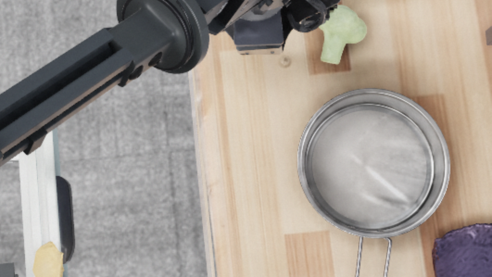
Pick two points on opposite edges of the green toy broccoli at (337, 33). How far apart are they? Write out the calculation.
Real size: about 3.5 cm
Edges: (322, 50), (357, 14)
Apparent size = sqrt((357 - 322)^2 + (50 - 14)^2) = 50 px
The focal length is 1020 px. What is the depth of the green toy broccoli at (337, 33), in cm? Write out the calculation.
Depth = focal length * real size / apparent size = 1020 * 3.5 / 50 = 71.4 cm
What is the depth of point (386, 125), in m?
0.710
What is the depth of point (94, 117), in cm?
135.5
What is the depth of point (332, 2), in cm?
62.9
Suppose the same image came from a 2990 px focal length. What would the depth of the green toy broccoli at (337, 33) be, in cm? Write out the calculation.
Depth = focal length * real size / apparent size = 2990 * 3.5 / 50 = 209.3 cm
